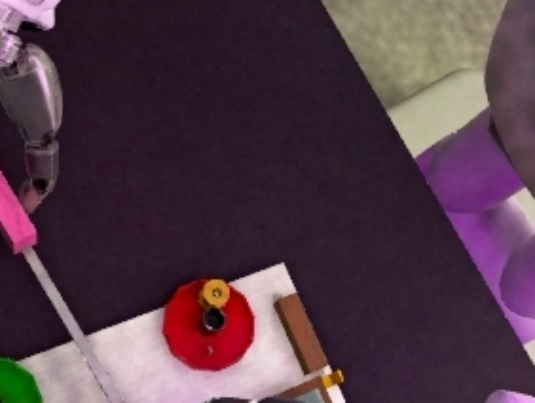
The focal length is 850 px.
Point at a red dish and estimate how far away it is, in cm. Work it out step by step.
Location: (196, 326)
Opposite edges: (188, 284), (228, 366)
Apparent size = √((228 − 188)² + (366 − 284)²) = 91 px
Real size ≈ 7.5 cm
Distance from the camera = focal length × real size ÷ apparent size = 850 × 7.5 ÷ 91 = 70.1 cm
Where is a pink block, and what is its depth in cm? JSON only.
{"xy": [2, 198], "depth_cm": 61.6}
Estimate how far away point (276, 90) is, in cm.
78.6
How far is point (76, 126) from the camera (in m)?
0.719
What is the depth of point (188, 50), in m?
0.772
